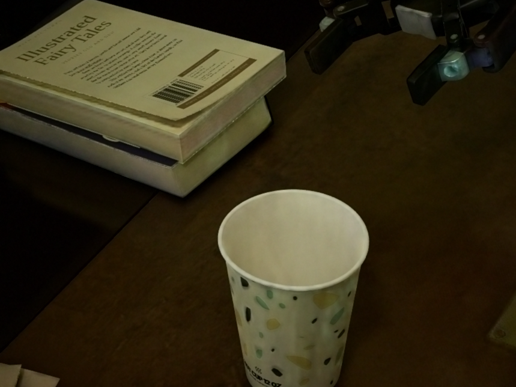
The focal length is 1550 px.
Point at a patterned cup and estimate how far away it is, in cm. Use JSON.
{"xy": [277, 295], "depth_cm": 88.9}
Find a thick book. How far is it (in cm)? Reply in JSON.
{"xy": [54, 133], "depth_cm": 115.0}
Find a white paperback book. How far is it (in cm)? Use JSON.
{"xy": [140, 103], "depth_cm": 109.6}
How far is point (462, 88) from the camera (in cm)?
121.5
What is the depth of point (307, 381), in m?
0.945
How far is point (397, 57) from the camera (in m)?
1.246
